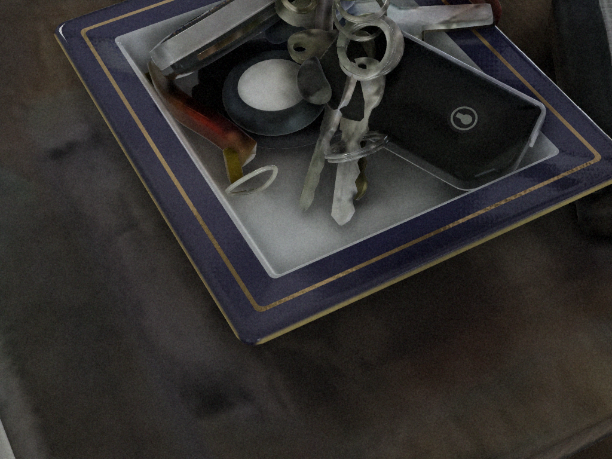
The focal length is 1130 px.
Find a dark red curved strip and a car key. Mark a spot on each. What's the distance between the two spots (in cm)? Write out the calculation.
Dark red curved strip: pixel (177, 100), depth: about 40.4 cm
Car key: pixel (225, 32), depth: about 39.6 cm
Difference across the image: about 2.9 cm
Depth difference = 40.4 - 39.6 = 0.8 cm
Total distance = sqrt(difference across the image^2 + depth difference^2) = sqrt(2.9^2 + 0.8^2) = 3.0 cm
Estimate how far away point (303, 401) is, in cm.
34.2
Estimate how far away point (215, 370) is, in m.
0.351
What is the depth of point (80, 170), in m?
0.408
